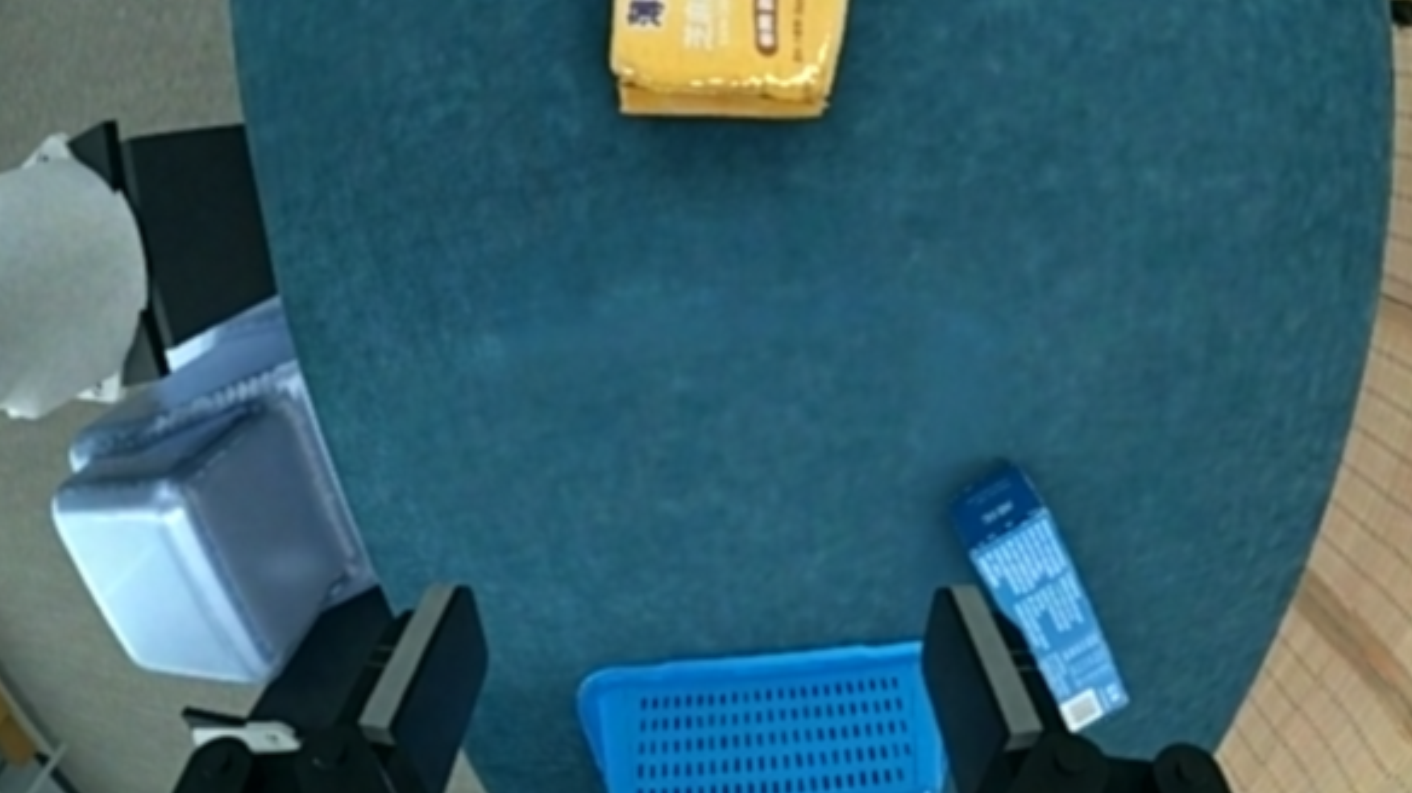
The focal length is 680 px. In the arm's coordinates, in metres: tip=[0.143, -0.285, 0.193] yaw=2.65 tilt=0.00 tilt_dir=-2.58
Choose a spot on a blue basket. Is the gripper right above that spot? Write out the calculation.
Blue basket: pixel (617, 724)
Where the gripper would land: (713, 305)
Offset right in the image ~ -0.064 m
Offset up in the image ~ -0.262 m
Image right, in the arm's axes = (cos(yaw), sin(yaw)) = (cos(2.65), sin(2.65)) = (-0.882, 0.472)
Image up, in the arm's axes = (-sin(yaw), cos(yaw)) = (-0.472, -0.882)
Move = offset right * image right + offset up * image up = -0.064 * (-0.882, 0.472) + (-0.262) * (-0.472, -0.882) = (0.180, 0.201) m
Goal = tip + move = (0.143, -0.285) + (0.180, 0.201) = (0.323, -0.084) m
Length of the move = sqrt(0.180**2 + 0.201**2) = 0.270 m
Lined up (within 0.02 m)? 0.270 >= 0.02, so no
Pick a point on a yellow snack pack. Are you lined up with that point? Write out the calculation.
Yellow snack pack: pixel (745, 42)
Where the gripper would land: (713, 305)
Offset right in the image ~ 0.014 m
Offset up in the image ~ 0.120 m
Image right, in the arm's axes = (cos(yaw), sin(yaw)) = (cos(2.65), sin(2.65)) = (-0.882, 0.472)
Image up, in the arm's axes = (-sin(yaw), cos(yaw)) = (-0.472, -0.882)
Move = offset right * image right + offset up * image up = 0.014 * (-0.882, 0.472) + 0.120 * (-0.472, -0.882) = (-0.069, -0.099) m
Goal = tip + move = (0.143, -0.285) + (-0.069, -0.099) = (0.074, -0.384) m
Length of the move = sqrt((-0.069)**2 + (-0.099)**2) = 0.121 m
Lined up (within 0.02 m)? 0.121 >= 0.02, so no
